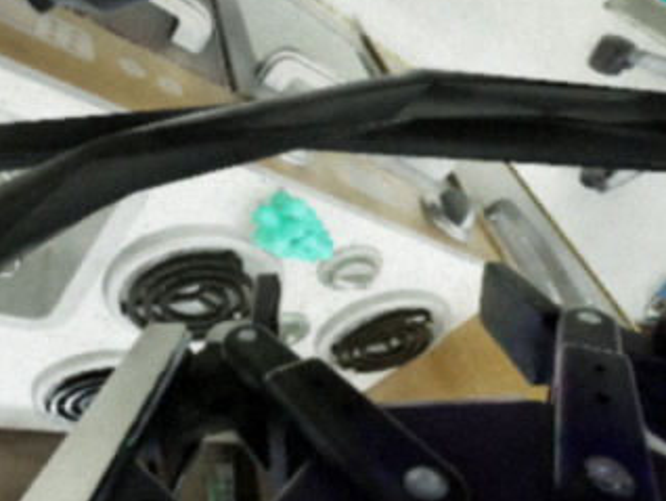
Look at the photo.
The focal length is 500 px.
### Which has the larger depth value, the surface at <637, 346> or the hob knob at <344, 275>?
That would be the hob knob at <344, 275>.

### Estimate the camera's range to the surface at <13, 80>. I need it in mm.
Approximately 224 millimeters.

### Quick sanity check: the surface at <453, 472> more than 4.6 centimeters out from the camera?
Yes

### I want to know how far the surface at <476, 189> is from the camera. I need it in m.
Maybe 0.644 meters.

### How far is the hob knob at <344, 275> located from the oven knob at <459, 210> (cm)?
Around 13.6 centimeters.

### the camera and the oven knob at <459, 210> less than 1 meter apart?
Yes

